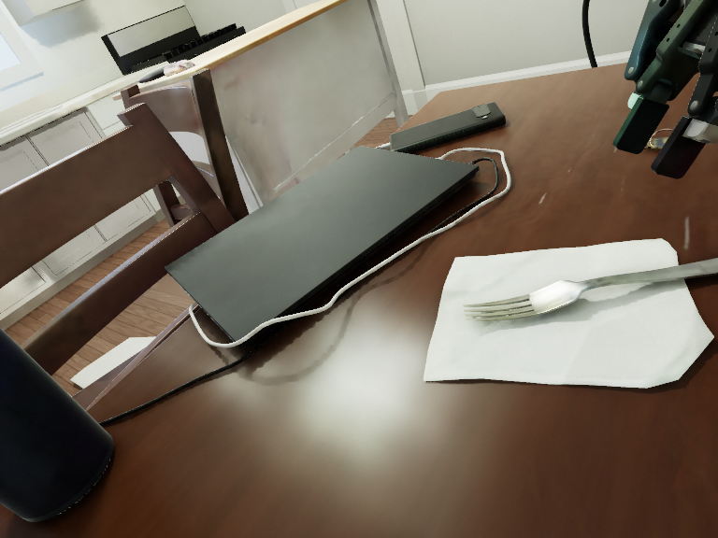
what depth is the white cable at x=460, y=219 at
Tell me briefly.
Answer:
Estimated at 0.47 metres.
what depth is the point at x=97, y=438 at
Tell me briefly.
Answer:
Estimated at 0.36 metres.
what depth is the point at x=336, y=261 at
Tell me briefly.
Answer:
Estimated at 0.45 metres.
what depth is the silver fork at x=538, y=298 at
Tell me briefly.
Answer:
Estimated at 0.34 metres.
what depth is the black laptop at x=368, y=188 at
Tell me briefly.
Answer:
Estimated at 0.56 metres.
what depth is the black phone at x=475, y=123 at
Tell me briefly.
Answer:
Estimated at 0.64 metres.
What depth would a depth sensor at the camera report for the chair at x=38, y=224? Answer in a sentence.
Answer:
The camera is 0.51 metres from the chair at x=38, y=224.
Could you check if the point at x=468, y=389 is closer to the camera than 0.14 metres? Return a boolean.
Answer:
false
